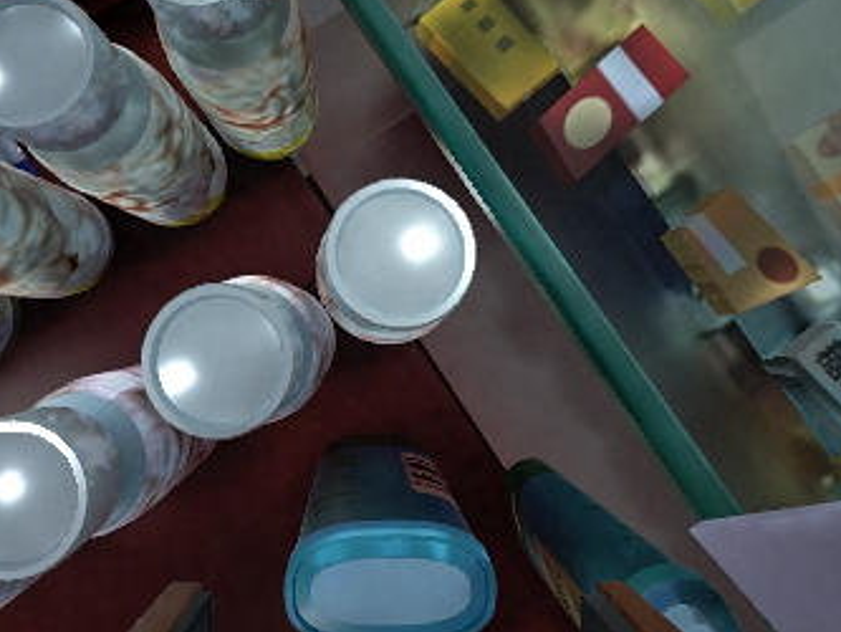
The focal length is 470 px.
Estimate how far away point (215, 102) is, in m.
0.121
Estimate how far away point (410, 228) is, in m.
0.088
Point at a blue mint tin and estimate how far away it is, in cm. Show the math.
Pixel: (412, 549)
Edges: (298, 542), (479, 542)
Apparent size = 479 - 298 = 181 px
Actual size: about 3.5 cm
Depth = focal length * actual size / apparent size = 470 * 3.5 / 181 = 9.1 cm
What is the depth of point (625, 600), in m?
0.062
